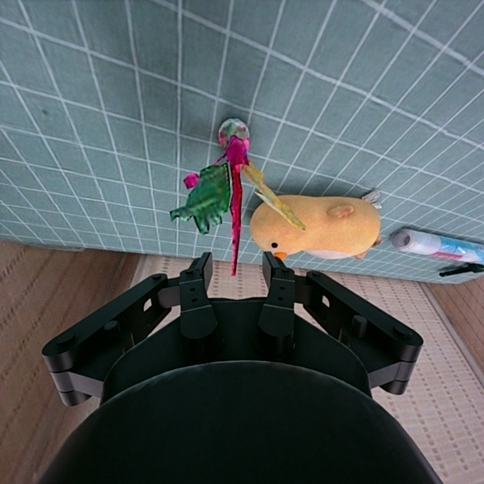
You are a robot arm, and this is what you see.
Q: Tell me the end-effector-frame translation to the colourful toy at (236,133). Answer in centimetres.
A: left: 0.1 centimetres, up: 12.4 centimetres, forward: 8.4 centimetres
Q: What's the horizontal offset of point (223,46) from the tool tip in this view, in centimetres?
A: left: 1.1 centimetres
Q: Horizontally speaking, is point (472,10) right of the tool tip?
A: yes
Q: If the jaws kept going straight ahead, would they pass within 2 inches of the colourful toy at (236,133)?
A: no
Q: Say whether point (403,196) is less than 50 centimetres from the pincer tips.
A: yes
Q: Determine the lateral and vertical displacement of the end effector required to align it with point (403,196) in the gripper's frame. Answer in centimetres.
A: right: 28.7 centimetres, up: 5.1 centimetres
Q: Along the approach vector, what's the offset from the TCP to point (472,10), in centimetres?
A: 4.4 centimetres
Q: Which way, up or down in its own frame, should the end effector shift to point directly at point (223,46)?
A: up
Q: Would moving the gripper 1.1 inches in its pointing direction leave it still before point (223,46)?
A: yes
